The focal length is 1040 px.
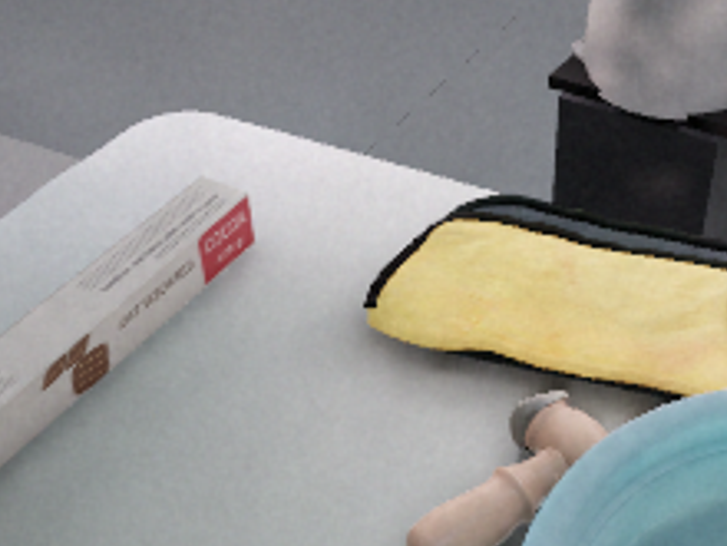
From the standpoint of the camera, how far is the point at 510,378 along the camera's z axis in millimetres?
605

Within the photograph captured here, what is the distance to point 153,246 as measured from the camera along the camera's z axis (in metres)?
0.645

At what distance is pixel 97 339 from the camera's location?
0.605 metres

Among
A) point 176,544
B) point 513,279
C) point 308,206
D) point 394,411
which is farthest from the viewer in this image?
point 308,206

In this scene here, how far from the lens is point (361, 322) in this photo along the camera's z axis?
652 millimetres

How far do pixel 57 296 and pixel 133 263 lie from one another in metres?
0.047

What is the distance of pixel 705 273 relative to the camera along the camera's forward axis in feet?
2.070

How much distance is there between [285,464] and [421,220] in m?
0.231

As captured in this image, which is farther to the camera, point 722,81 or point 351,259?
point 722,81

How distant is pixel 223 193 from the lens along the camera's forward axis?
687 millimetres

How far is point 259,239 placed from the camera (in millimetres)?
725

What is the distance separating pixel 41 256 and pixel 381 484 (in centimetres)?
30.9

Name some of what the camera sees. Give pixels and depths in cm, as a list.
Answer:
- long white box [100,306]: 60.4 cm
- mallet [563,435]: 52.2 cm

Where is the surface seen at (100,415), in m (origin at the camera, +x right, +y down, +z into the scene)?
(-0.146, 0.079, 0.605)

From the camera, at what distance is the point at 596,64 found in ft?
2.789

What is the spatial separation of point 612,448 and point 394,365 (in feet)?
0.686

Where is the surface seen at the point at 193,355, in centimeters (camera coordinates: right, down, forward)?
(-10.0, 4.9, 63.8)

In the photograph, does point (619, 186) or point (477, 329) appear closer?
point (477, 329)
